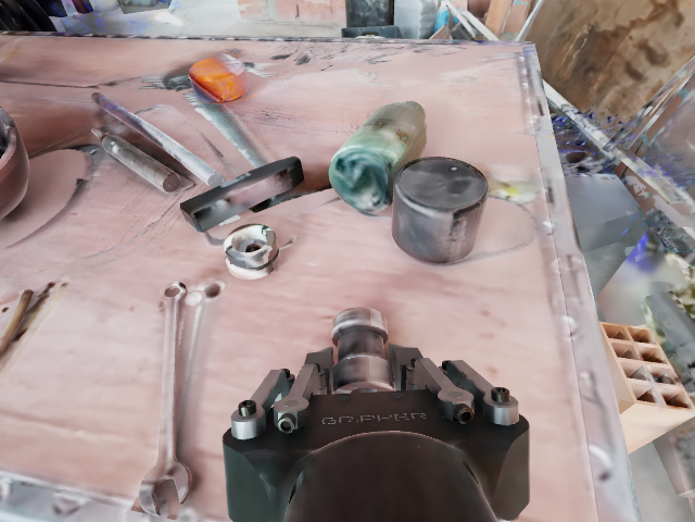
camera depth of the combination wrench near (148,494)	183 mm.
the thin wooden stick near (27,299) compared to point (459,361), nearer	Point (459,361).
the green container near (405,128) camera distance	317 mm.
